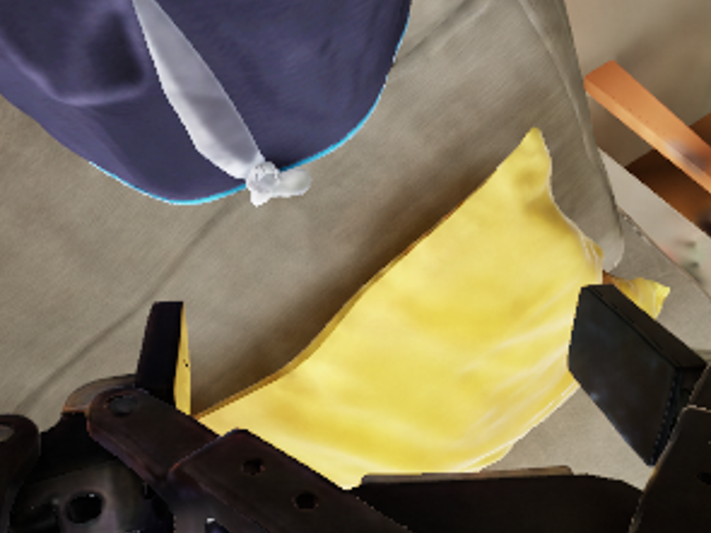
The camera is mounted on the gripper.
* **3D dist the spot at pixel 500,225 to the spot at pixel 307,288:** 18 centimetres
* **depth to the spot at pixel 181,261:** 52 centimetres
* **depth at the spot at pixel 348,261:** 63 centimetres
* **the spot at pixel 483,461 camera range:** 73 centimetres
